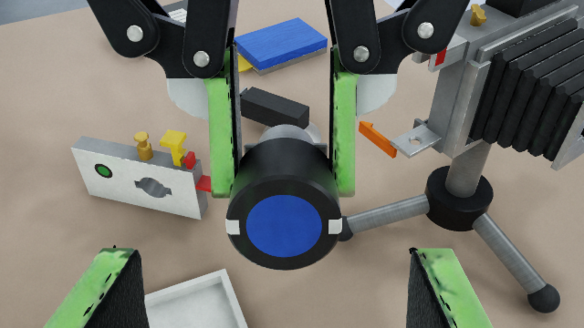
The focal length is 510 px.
the grey rectangular plate at pixel [110, 172] distance to camera	0.409 meters
the rectangular block at pixel [268, 53] depth beyond the lens at pixel [283, 172]	0.427 meters
range to the spot at pixel [165, 149]	0.482 meters
estimated depth of the spot at pixel [551, 322]	0.353 meters
the spot at pixel [391, 164] camera depth	0.467 meters
the spot at pixel [360, 90] distance to camera	0.155 meters
camera depth of the spot at pixel [36, 156]	0.476 meters
